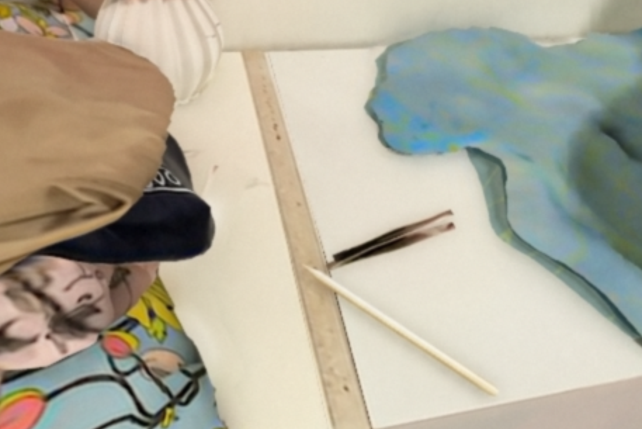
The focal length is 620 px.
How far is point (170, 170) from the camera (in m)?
0.312
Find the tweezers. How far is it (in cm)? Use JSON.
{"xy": [392, 242], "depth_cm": 36.4}
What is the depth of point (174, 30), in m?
0.394
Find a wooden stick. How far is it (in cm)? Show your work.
Pixel: (489, 386)
Endpoints: (303, 264), (497, 393)
Size in the image = √((497 - 303)² + (393 - 264)²) = 233 px
True size ≈ 11.9 cm
Distance = focal length · true size / size in the image = 620 · 11.9 / 233 = 31.7 cm
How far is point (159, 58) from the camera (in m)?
0.396
